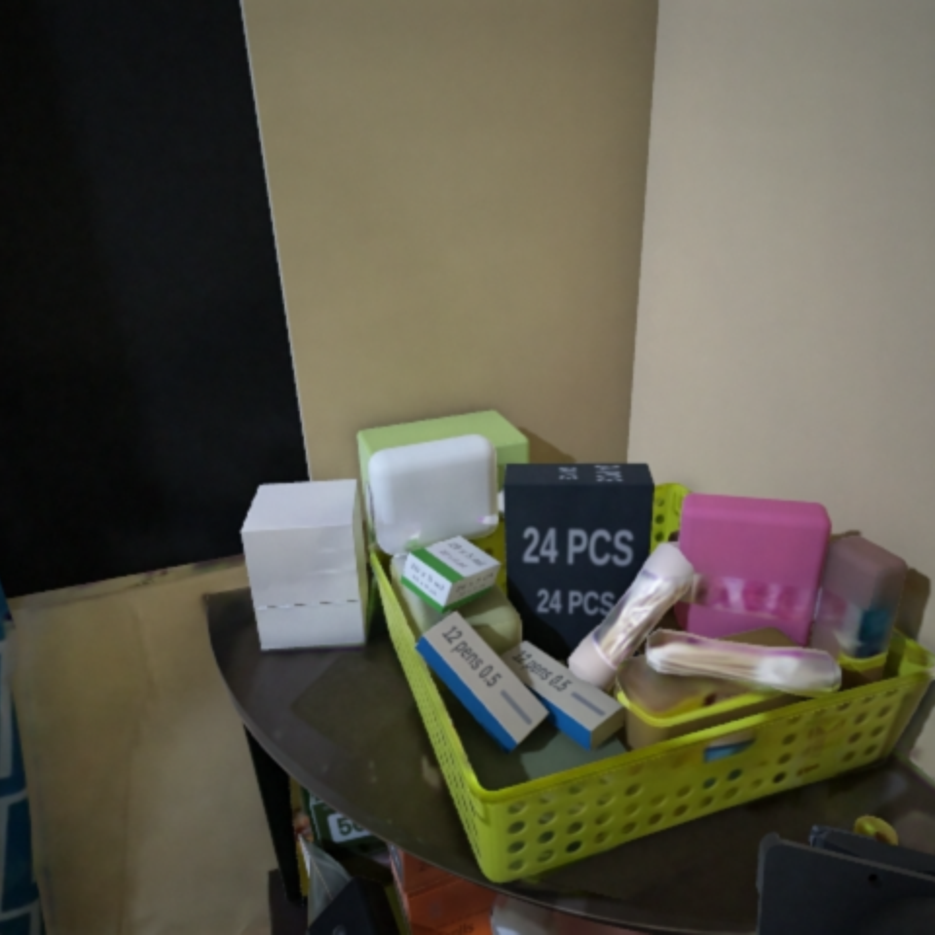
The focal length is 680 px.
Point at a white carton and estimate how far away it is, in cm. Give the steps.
Position in the image: (316, 523)
Opposite edges: (243, 547), (364, 538)
Size in the image = √((364 - 243)² + (547 - 538)²) = 121 px
Actual size ≈ 8.9 cm
Depth = focal length · actual size / size in the image = 680 · 8.9 / 121 = 50.0 cm
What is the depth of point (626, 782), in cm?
32.3
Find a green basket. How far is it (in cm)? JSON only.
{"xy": [774, 750], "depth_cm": 34.9}
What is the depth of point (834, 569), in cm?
36.3
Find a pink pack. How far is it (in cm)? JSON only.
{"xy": [729, 558], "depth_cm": 38.0}
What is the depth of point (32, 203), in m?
0.45
